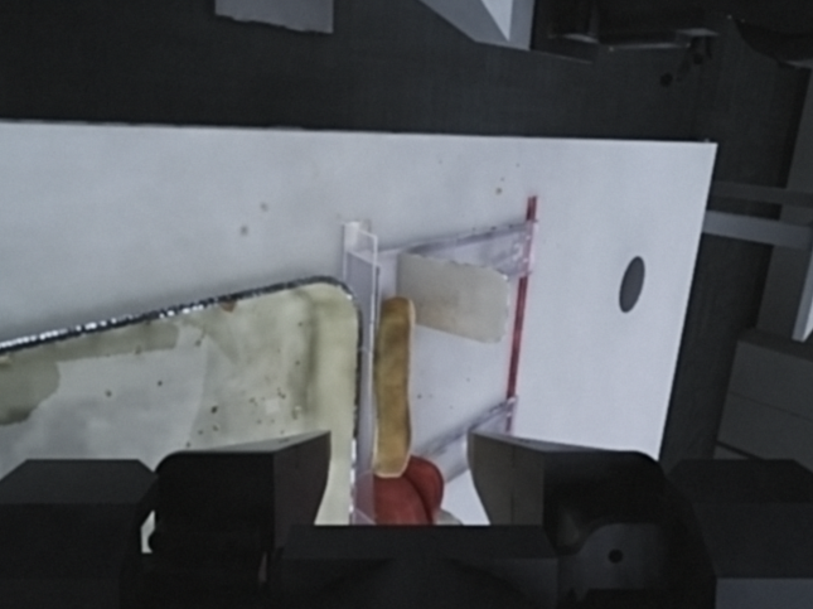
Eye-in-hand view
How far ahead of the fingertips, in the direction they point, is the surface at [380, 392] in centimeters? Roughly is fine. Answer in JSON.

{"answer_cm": 3}

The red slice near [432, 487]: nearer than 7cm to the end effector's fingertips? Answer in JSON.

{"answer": false}

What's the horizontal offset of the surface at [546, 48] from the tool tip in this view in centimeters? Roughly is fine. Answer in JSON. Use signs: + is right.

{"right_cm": 9}

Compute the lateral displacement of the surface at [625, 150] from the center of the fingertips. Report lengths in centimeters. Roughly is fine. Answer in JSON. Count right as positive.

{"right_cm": 21}

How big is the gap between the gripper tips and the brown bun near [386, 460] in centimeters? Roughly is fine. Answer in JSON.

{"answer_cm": 5}

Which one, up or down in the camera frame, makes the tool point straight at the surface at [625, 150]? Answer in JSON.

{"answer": "up"}

